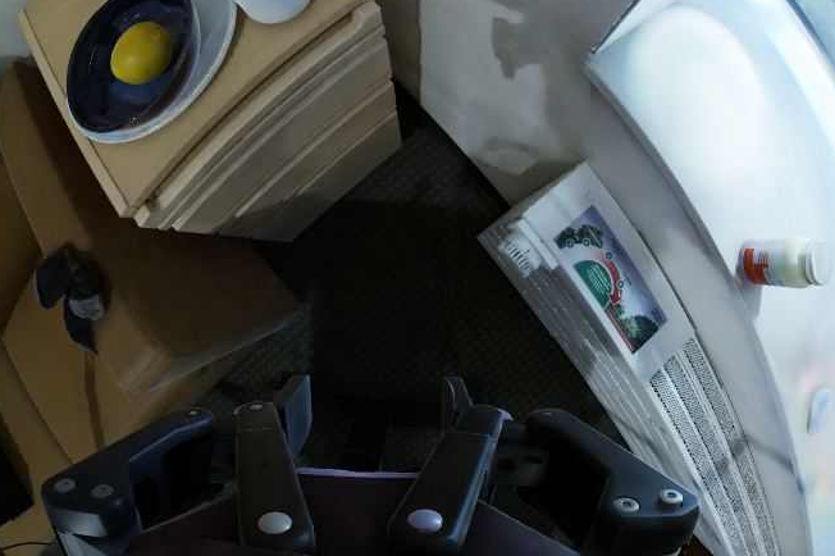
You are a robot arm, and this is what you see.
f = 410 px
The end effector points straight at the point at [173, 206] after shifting 0.268 metres to the left and 0.118 metres up.
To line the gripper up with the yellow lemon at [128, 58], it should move 0.265 metres to the left and 0.268 metres up.
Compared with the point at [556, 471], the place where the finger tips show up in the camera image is higher.
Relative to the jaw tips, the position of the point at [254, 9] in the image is higher.
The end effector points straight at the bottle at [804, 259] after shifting 0.366 metres to the right and 0.068 metres up.
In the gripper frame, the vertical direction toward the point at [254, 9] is up.
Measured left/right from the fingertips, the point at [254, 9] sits 0.136 metres to the left.
